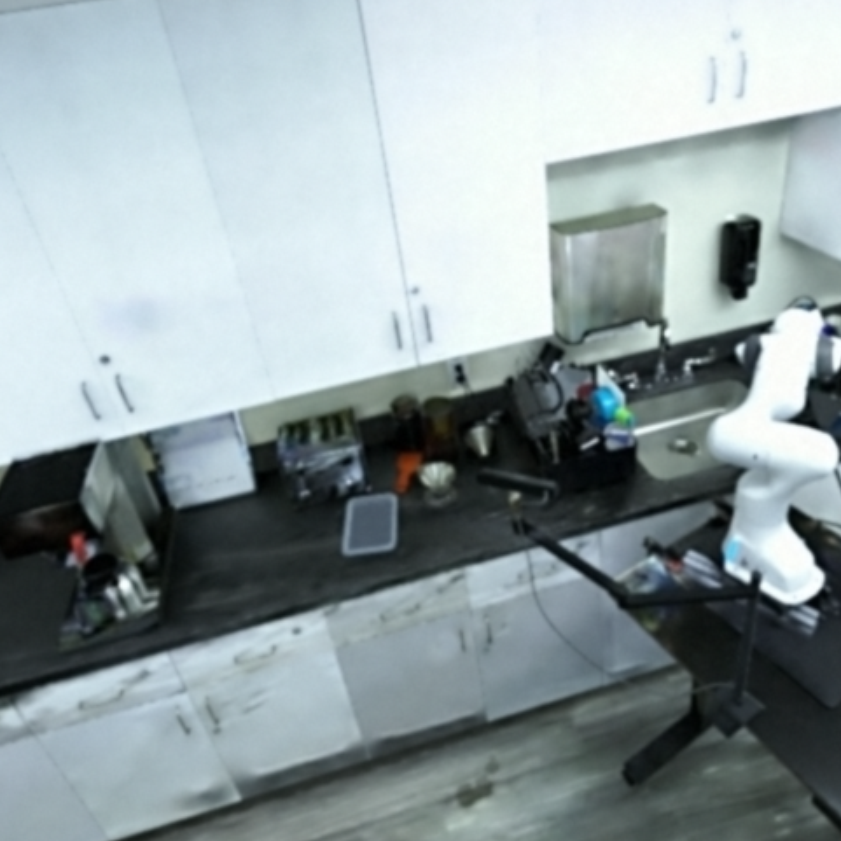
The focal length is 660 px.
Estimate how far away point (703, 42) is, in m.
1.61
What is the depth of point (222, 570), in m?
1.88
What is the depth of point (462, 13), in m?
1.46
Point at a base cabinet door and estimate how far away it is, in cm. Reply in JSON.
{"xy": [287, 708], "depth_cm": 192.2}
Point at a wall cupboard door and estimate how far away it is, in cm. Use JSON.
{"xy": [481, 228], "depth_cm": 169.8}
